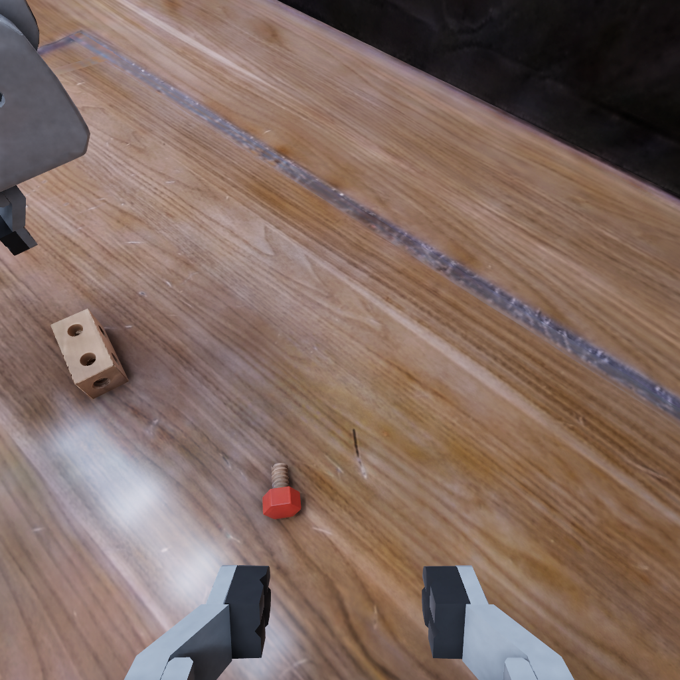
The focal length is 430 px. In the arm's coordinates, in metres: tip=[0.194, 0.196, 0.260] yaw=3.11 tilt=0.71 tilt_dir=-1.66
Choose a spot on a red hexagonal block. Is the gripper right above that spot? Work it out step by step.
Red hexagonal block: pixel (277, 499)
Where the gripper would land: (330, 583)
Error right in the image ≈ -0.037 m
Error up in the image ≈ 0.050 m
Image right, in the arm's axes = (cos(yaw), sin(yaw)) = (cos(3.11), sin(3.11)) = (-1.000, 0.032)
Image up, in the arm's axes = (-sin(yaw), cos(yaw)) = (-0.032, -1.000)
Move = error right * image right + error up * image up = -0.037 * (-1.000, 0.032) + 0.050 * (-0.032, -1.000) = (0.035, -0.051) m
Goal = tip + move = (0.194, 0.196) + (0.035, -0.051) = (0.229, 0.145) m
Length of the move = sqrt(0.035^2 + (-0.051)^2) = 0.062 m
Lined up (within 0.02 m)? 0.062 >= 0.02, so no
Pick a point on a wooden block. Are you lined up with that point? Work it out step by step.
Wooden block: pixel (91, 375)
Where the gripper would land: (330, 583)
Error right in the image ≈ -0.179 m
Error up in the image ≈ 0.135 m
Image right, in the arm's axes = (cos(yaw), sin(yaw)) = (cos(3.11), sin(3.11)) = (-1.000, 0.032)
Image up, in the arm's axes = (-sin(yaw), cos(yaw)) = (-0.032, -1.000)
Move = error right * image right + error up * image up = -0.179 * (-1.000, 0.032) + 0.135 * (-0.032, -1.000) = (0.175, -0.141) m
Goal = tip + move = (0.194, 0.196) + (0.175, -0.141) = (0.369, 0.055) m
Length of the move = sqrt(0.175^2 + (-0.141)^2) = 0.225 m
Lined up (within 0.02 m)? 0.225 >= 0.02, so no
